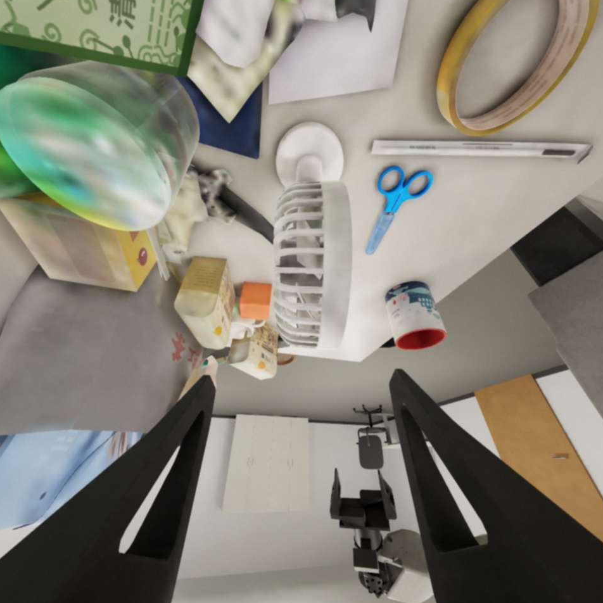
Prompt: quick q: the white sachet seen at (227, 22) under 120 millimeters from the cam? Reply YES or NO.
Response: NO.

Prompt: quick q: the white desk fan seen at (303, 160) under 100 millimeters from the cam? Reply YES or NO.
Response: NO.

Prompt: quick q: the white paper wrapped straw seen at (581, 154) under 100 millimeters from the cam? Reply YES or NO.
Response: NO.

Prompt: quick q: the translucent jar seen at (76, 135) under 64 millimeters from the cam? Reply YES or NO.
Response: NO.

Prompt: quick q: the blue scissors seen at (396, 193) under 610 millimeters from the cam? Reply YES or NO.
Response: YES.

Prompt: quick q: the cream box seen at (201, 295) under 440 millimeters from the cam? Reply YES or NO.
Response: YES.

